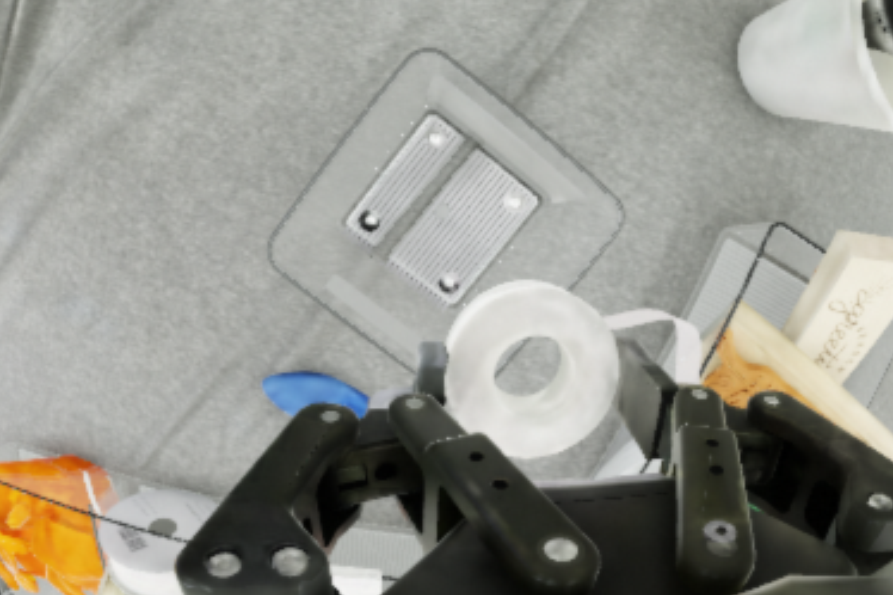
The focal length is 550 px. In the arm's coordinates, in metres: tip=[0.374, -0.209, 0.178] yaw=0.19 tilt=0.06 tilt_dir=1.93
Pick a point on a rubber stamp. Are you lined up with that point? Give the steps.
Rubber stamp: pixel (846, 299)
Spot straight below the gripper: (499, 298)
Error right in the image ≈ 0.162 m
Error up in the image ≈ 0.009 m
Image right, in the arm's axes = (cos(yaw), sin(yaw)) = (cos(0.19), sin(0.19)) = (0.982, 0.189)
Image up, in the arm's axes = (-sin(yaw), cos(yaw)) = (-0.189, 0.982)
Move = error right × image right + error up × image up = 0.162 × (0.982, 0.189) + 0.009 × (-0.189, 0.982) = (0.157, 0.039) m
Target = tip + move = (0.374, -0.209) + (0.157, 0.039) = (0.531, -0.170) m
Distance to move = √(0.157² + 0.039²) = 0.162 m
Lined up (within 0.02 m)? 0.162 ≥ 0.02, so no
